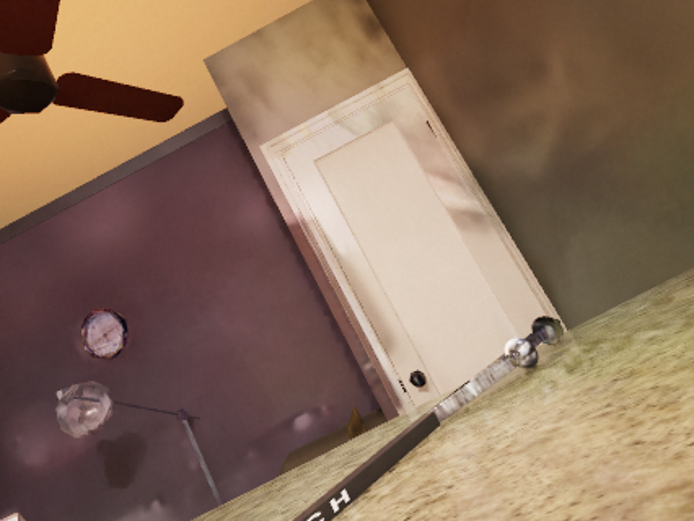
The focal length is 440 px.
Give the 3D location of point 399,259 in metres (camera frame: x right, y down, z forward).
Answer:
(0.195, 0.004, 1.809)

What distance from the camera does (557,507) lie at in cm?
24.6

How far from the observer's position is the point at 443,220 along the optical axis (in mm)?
1836

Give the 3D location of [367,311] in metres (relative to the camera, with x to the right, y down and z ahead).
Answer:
(0.066, 0.209, 1.763)

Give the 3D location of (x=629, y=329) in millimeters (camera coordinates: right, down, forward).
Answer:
(293, 76, 508)

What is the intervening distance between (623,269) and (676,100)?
0.513 m

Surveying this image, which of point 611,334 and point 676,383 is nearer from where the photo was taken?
point 676,383

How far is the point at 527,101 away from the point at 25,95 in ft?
4.725

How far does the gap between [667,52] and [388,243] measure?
107.0 cm

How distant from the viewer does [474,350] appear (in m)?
1.753

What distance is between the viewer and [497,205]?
1.790m

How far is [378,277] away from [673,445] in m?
1.540

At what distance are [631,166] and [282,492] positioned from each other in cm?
102.2

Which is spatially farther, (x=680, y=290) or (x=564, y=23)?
(x=564, y=23)

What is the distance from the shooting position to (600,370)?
42.5 cm

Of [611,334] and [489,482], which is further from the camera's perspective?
[611,334]

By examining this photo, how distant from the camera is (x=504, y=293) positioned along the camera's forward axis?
1779 mm

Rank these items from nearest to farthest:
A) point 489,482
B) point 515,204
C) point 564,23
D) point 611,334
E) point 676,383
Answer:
point 489,482 → point 676,383 → point 611,334 → point 564,23 → point 515,204

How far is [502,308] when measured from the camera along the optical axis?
1776mm

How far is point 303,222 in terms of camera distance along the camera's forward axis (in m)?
1.804

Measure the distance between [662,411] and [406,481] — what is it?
188 millimetres

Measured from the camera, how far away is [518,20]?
118.2cm

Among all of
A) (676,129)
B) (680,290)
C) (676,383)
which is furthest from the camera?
(676,129)
